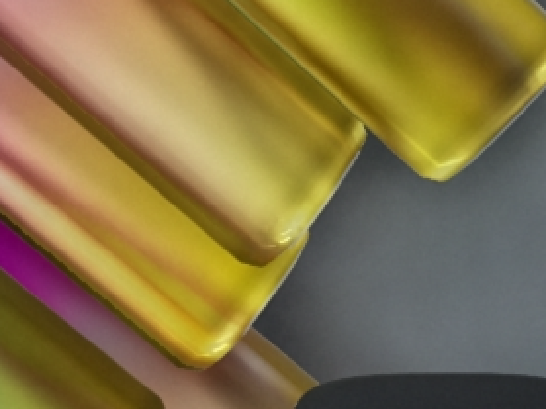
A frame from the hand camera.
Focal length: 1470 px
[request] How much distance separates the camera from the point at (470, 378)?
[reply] 9.7 centimeters
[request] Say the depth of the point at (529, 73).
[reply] 14.3 centimeters
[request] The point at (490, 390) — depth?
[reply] 9.6 centimeters
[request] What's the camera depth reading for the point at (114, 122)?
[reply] 13.9 centimeters
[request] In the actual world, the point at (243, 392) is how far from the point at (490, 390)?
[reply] 6.5 centimeters
